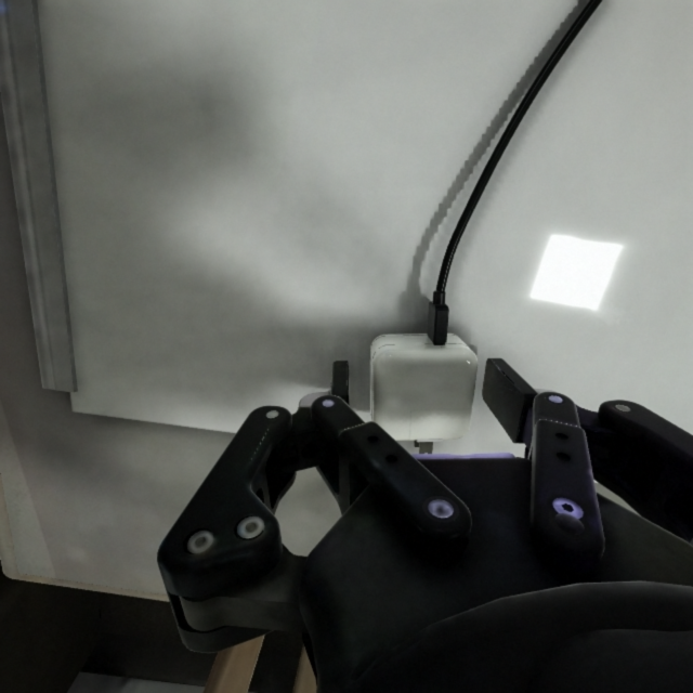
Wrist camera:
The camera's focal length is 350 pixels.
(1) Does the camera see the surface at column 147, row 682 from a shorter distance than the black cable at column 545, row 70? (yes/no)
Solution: no
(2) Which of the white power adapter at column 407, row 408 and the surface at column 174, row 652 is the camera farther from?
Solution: the surface at column 174, row 652
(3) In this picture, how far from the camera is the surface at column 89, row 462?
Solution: 8.2 inches
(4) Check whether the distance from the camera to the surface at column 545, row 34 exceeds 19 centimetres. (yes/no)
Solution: no
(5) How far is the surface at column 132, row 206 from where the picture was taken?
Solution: 5.9 inches
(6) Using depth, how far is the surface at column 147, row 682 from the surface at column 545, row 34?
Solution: 78.6 inches
